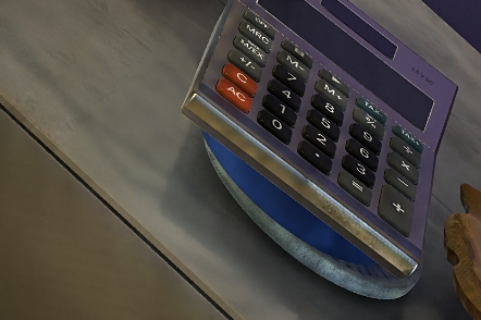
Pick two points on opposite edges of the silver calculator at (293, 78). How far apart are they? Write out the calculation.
Real size ~ 10.2 cm
Edge pixels: (217, 20), (433, 184)
Size in the image = sqrt((433 - 217)**2 + (184 - 20)**2) = 271 px
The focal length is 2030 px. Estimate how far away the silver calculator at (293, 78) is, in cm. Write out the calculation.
Depth = focal length * real size / size in the image = 2030 * 10.2 / 271 = 76.4 cm
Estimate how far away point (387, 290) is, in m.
0.762
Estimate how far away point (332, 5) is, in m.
0.803
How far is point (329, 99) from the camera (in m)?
0.751
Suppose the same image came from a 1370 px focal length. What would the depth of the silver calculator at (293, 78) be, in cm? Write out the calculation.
Depth = focal length * real size / size in the image = 1370 * 10.2 / 271 = 51.6 cm
